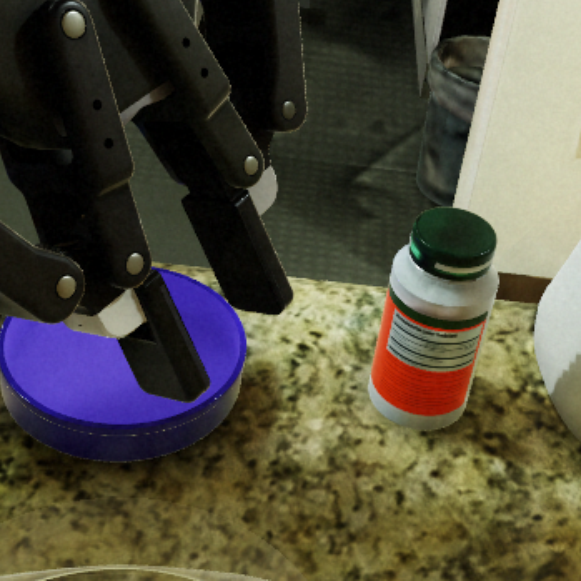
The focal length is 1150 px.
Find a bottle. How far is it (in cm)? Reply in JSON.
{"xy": [420, 305], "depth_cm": 52.2}
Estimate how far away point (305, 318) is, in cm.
61.8
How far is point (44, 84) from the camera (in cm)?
25.0
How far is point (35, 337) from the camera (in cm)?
56.8
